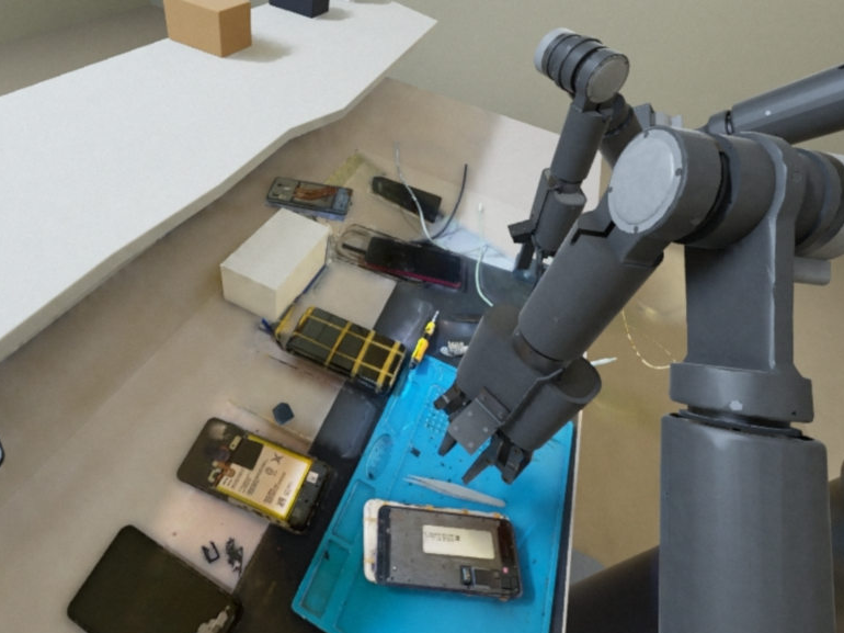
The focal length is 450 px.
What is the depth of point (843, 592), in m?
0.421
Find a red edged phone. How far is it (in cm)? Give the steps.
Pixel: (426, 263)
Edges: (367, 250), (460, 272)
Apparent size = √((460 - 367)² + (272 - 250)²) = 96 px
True size ≈ 16.4 cm
Distance from the camera = focal length · true size / apparent size = 450 · 16.4 / 96 = 76.9 cm
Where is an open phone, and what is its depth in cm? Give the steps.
Pixel: (417, 555)
Edges: (374, 544), (518, 559)
Apparent size = √((518 - 374)² + (559 - 544)²) = 145 px
True size ≈ 15.1 cm
Distance from the camera = focal length · true size / apparent size = 450 · 15.1 / 145 = 46.9 cm
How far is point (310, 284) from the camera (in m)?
0.716
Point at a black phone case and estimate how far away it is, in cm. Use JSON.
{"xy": [164, 628], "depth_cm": 39.5}
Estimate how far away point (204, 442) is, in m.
0.510
